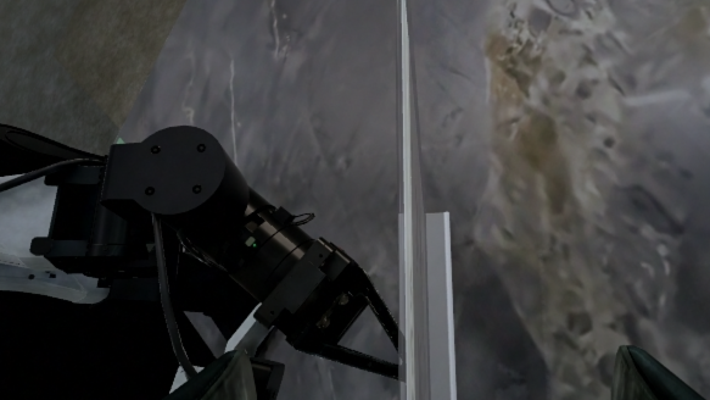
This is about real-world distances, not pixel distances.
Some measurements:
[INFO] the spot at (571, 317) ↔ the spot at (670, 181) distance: 12.6 cm
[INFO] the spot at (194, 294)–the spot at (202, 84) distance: 36.2 cm
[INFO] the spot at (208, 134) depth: 36.9 cm
